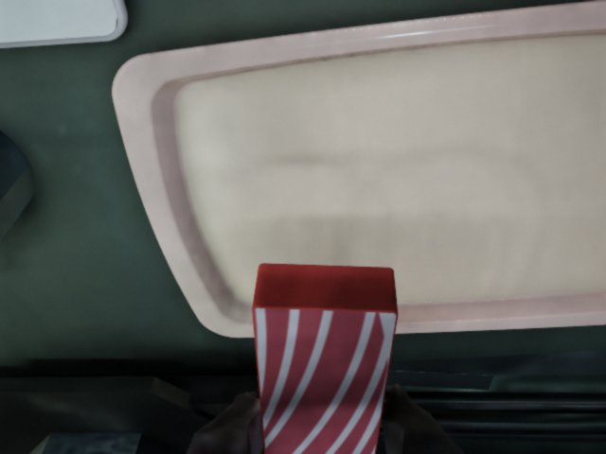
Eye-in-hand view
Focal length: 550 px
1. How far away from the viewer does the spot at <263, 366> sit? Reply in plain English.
The camera is 104 millimeters from the spot at <263, 366>.
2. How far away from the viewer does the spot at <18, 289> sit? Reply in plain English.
The camera is 279 millimeters from the spot at <18, 289>.
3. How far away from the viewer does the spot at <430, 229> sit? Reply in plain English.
The camera is 231 millimeters from the spot at <430, 229>.
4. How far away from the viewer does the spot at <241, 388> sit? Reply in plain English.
The camera is 283 millimeters from the spot at <241, 388>.
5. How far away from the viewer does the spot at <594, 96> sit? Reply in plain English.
The camera is 188 millimeters from the spot at <594, 96>.
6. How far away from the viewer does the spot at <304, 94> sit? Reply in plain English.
The camera is 195 millimeters from the spot at <304, 94>.
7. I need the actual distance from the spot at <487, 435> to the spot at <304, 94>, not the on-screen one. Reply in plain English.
I'd say 223 millimeters.
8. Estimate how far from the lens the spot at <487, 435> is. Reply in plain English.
Its depth is about 305 millimeters.
